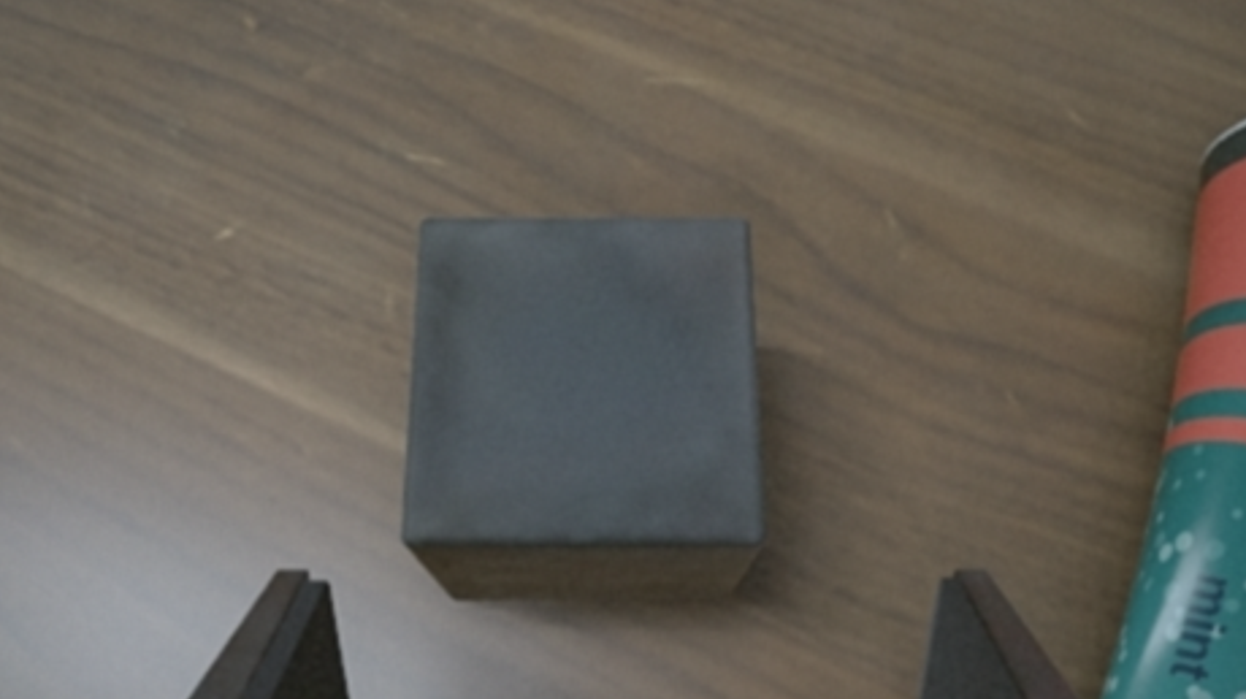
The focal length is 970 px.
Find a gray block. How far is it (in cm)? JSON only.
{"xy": [516, 415], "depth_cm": 15.0}
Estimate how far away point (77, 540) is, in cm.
19.3
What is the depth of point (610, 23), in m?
0.230
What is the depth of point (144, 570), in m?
0.191
